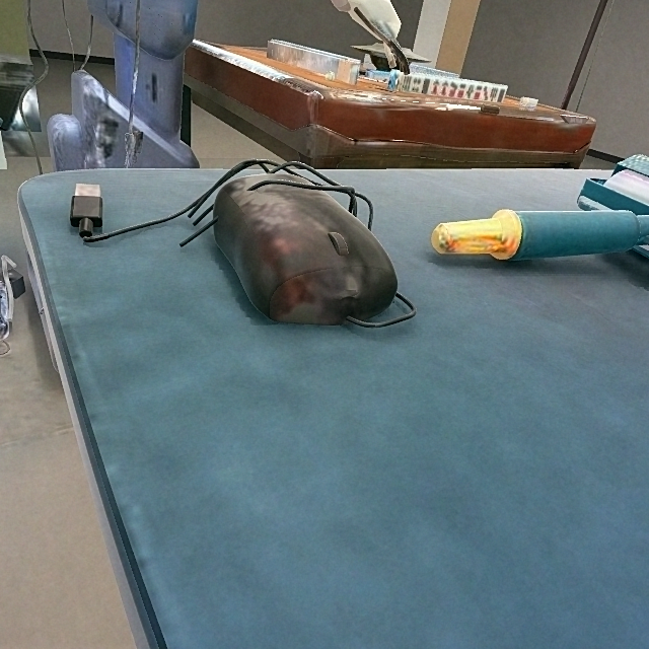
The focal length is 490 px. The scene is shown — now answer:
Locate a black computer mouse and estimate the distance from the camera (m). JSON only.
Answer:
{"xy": [277, 249], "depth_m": 0.203}

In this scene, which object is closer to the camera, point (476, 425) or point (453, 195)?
point (476, 425)

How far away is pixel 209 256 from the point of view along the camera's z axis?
0.829ft

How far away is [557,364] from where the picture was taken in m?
0.214

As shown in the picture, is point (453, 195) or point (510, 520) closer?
point (510, 520)

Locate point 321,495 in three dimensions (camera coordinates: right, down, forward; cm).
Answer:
(-0.1, 4.6, 13.5)

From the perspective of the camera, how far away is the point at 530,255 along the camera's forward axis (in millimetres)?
298

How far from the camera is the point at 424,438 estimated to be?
0.527 ft

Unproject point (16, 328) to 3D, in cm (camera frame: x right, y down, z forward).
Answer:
(-87.1, 1.0, 140.0)

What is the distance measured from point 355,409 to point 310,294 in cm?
5.6

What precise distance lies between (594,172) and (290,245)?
61.4 cm

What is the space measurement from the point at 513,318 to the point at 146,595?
0.202 meters

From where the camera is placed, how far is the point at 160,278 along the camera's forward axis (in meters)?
0.225

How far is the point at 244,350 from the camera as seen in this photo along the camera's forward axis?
18.7 cm

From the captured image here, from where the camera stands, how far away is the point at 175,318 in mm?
198

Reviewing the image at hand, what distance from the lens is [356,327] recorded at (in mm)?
215

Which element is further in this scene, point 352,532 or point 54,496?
point 54,496

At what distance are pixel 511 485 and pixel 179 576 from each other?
9.7 centimetres
